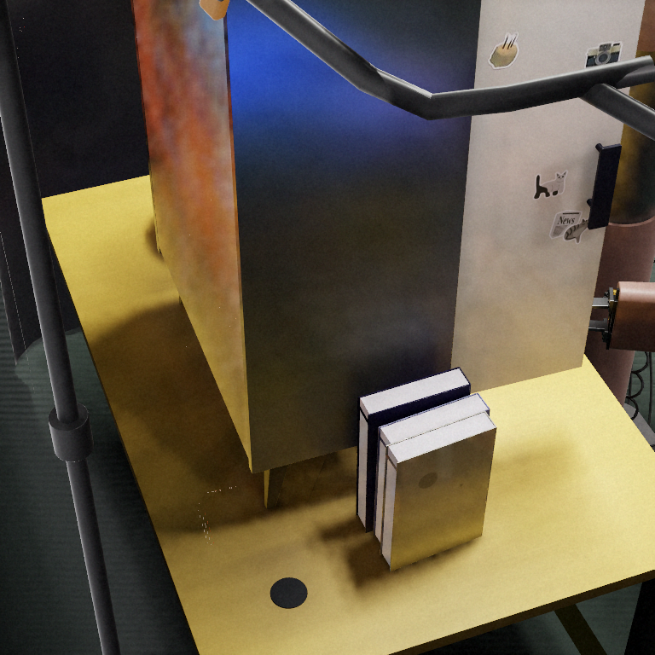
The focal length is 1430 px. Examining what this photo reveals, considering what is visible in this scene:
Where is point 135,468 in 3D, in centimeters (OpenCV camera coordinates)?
(-30.9, 22.7, 229.8)

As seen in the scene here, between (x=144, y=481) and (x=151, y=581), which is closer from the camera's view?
(x=144, y=481)

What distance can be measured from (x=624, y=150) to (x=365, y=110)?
93.4 cm

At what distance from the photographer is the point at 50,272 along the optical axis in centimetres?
108.4

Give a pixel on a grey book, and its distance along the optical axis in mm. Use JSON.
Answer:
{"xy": [390, 437], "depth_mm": 2011}

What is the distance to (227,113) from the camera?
171.5 cm

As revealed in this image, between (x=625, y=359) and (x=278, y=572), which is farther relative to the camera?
(x=625, y=359)

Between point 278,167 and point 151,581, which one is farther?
point 151,581

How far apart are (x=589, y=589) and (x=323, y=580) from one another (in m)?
0.396

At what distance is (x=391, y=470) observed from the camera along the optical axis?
2.015m

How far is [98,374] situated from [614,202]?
38.97 inches

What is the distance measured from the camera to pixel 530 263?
2.074m

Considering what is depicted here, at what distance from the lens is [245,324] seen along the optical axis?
192.5 centimetres

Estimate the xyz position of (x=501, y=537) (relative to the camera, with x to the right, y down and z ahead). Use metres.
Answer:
(0.267, 0.323, 2.196)

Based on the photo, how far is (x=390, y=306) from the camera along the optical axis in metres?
1.999

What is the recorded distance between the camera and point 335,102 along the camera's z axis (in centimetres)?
173.1

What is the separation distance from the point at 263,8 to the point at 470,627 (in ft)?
4.505

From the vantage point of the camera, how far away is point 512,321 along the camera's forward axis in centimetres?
214.5
